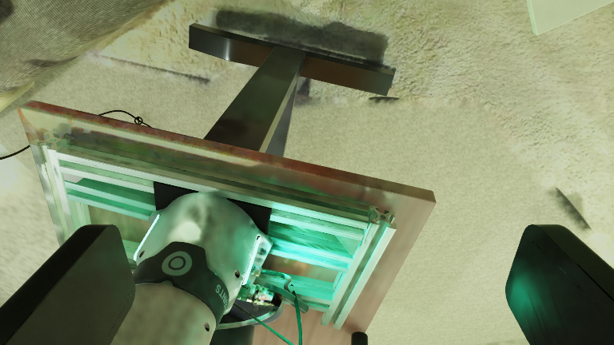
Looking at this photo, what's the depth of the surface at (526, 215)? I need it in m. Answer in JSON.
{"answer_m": 1.3}
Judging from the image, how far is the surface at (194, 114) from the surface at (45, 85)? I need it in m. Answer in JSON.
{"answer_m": 0.6}
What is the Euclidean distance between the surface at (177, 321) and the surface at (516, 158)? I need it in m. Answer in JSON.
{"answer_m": 1.3}
